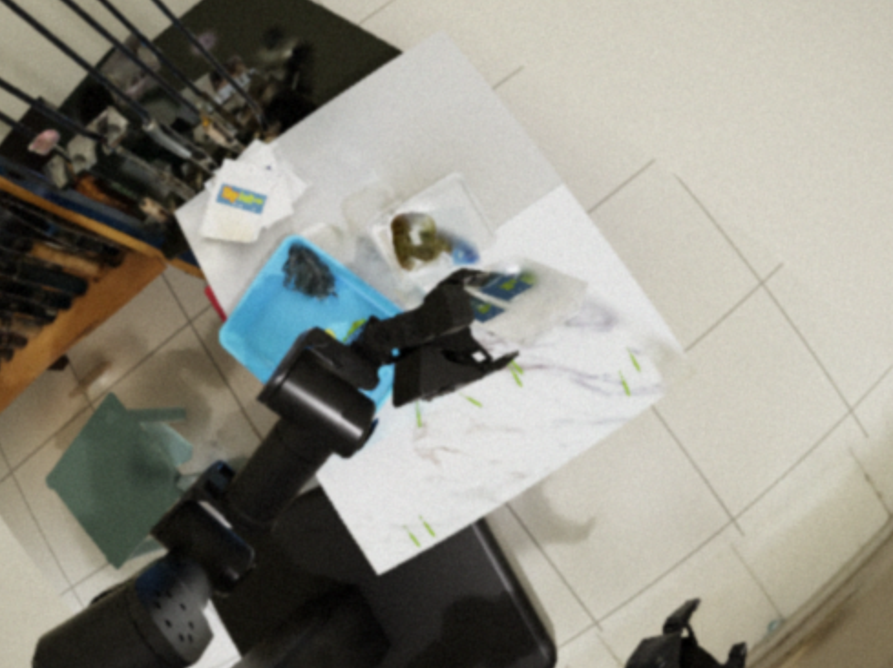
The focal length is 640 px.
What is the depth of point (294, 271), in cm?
108.6
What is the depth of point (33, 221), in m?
1.005
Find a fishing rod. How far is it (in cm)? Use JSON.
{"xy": [174, 185], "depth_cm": 110.5}
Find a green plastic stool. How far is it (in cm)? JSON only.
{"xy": [110, 469], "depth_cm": 125.0}
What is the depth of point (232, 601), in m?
1.195
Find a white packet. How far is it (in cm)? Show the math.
Location: (236, 218)
Endpoints: (225, 238), (251, 166)
Span in pixels = √((251 - 225)² + (238 - 166)²) = 77 px
Real span ≈ 14.0 cm
Distance from the camera = focal length × real span / span in pixels = 640 × 14.0 / 77 = 116.4 cm
